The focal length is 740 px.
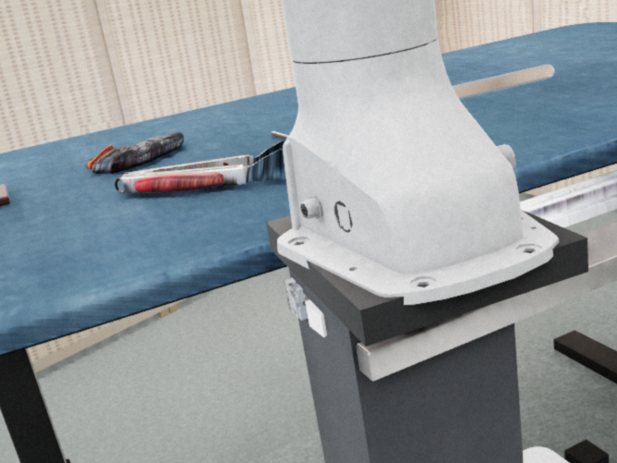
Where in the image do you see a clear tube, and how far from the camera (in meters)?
(543,73), 1.103 meters

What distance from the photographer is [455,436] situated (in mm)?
604

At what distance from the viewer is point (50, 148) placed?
1.222 m

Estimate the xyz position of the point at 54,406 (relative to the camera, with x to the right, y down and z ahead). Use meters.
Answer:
(-0.651, 0.449, 1.914)

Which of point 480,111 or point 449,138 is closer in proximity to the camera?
point 449,138

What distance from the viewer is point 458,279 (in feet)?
1.518

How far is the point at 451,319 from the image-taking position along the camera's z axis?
0.557 meters

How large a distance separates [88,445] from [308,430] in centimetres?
51.9

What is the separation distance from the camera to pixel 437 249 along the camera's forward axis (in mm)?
474

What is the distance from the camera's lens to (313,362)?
2.205 feet

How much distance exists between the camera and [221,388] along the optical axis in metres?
1.860

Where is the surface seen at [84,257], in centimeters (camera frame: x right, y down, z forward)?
(-20.9, 2.4, 69.7)

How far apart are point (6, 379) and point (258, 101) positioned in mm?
648

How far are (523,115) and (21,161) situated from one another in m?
0.751

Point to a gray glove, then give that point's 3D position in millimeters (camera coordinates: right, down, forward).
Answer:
(105, 161), at (-267, -92, 986)

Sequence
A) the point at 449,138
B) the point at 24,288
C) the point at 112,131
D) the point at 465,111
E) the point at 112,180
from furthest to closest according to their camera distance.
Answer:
the point at 112,131
the point at 112,180
the point at 24,288
the point at 465,111
the point at 449,138

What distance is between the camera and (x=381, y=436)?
0.578 metres

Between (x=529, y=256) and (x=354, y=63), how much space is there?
175 millimetres

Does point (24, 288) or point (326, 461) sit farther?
point (326, 461)
